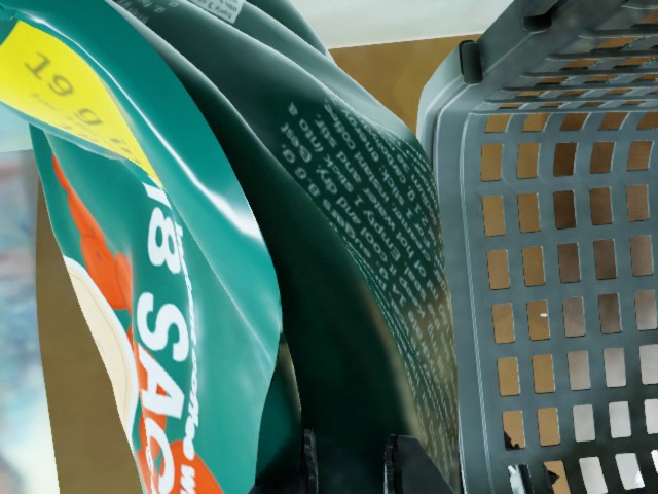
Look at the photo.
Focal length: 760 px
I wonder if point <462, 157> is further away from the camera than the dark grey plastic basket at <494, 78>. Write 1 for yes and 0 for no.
1

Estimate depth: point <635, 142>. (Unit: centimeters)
80.4

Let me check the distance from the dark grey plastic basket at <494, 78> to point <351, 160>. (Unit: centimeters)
22.8

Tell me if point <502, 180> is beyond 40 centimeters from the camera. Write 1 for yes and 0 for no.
1

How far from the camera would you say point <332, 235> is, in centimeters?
9.4

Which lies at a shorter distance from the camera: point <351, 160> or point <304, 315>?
point <304, 315>

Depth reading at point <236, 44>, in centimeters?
11.7

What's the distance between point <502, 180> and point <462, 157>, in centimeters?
3.0

